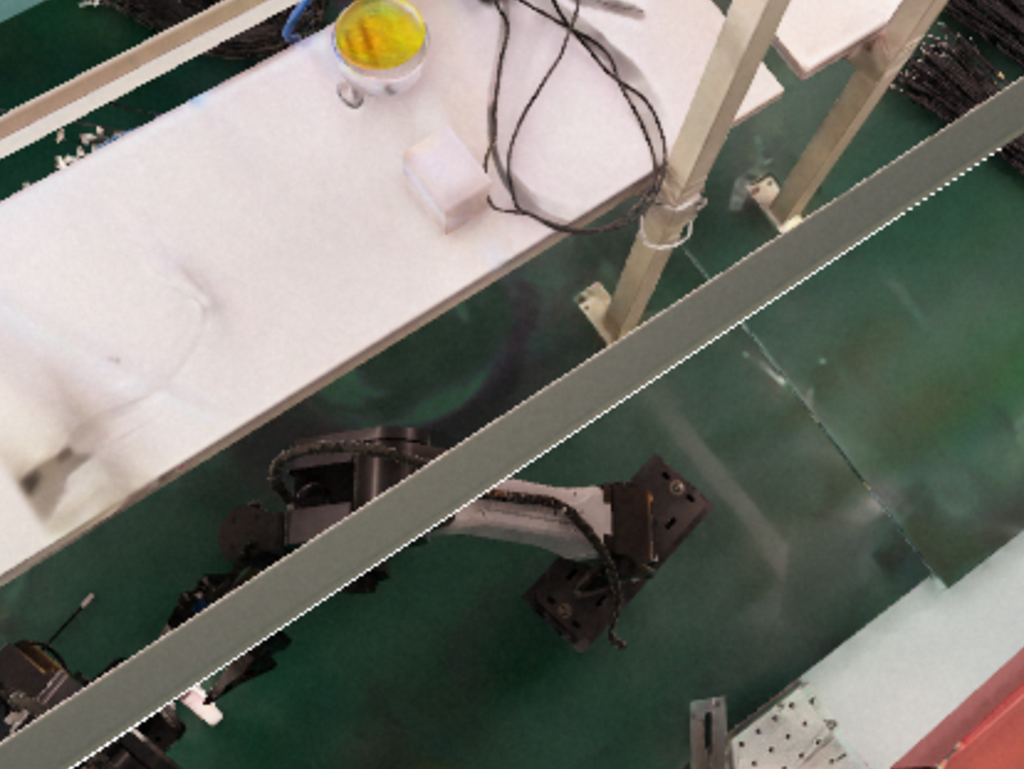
<question>What's the grasp width for the white box at 446,166?
[A] 8.2 cm [B] 4.6 cm</question>
<answer>[A] 8.2 cm</answer>
<question>Find the distance between the white box at 446,166 and the camera.
[A] 119.8 cm [B] 79.9 cm</question>
<answer>[A] 119.8 cm</answer>
